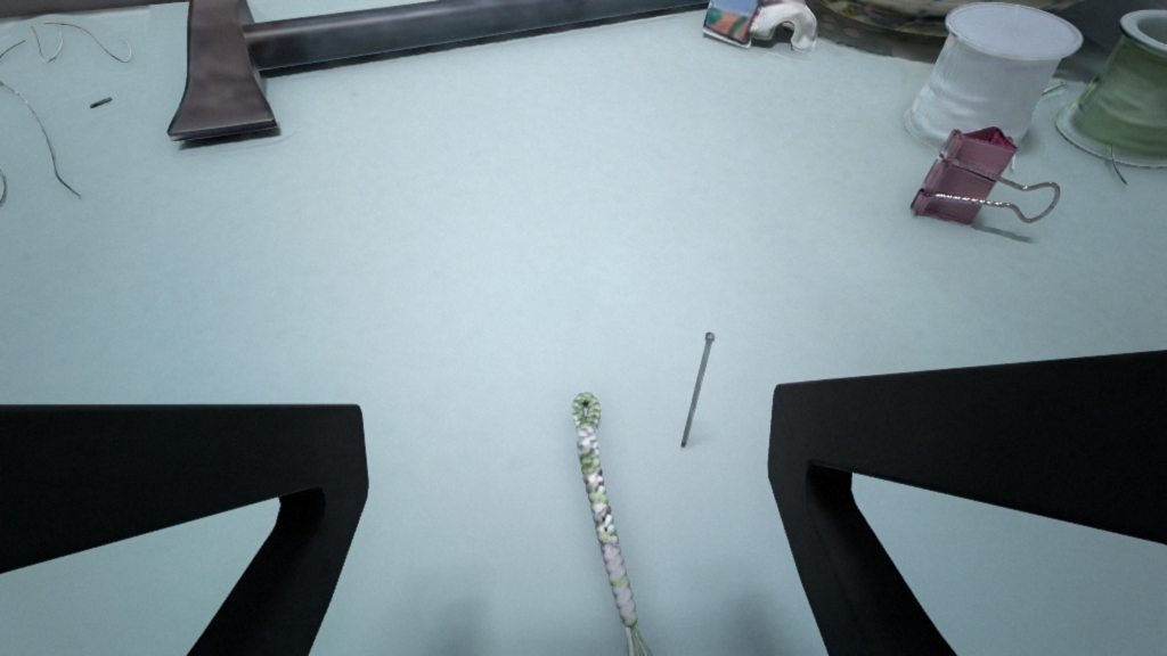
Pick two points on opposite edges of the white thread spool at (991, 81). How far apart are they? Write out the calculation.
Actual size ≈ 4.2 cm
Opposite edges: (938, 58), (1037, 101)
Size in the image = √((1037 − 938)² + (101 − 58)²) = 108 px
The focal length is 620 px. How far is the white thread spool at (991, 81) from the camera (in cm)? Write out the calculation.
Depth = focal length × actual size / size in the image = 620 × 4.2 / 108 = 24.1 cm
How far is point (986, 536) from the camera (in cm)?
15.2
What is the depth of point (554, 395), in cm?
17.9
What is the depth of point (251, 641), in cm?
6.4
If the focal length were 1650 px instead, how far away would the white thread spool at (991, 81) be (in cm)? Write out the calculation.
Depth = focal length × actual size / size in the image = 1650 × 4.2 / 108 = 64.2 cm
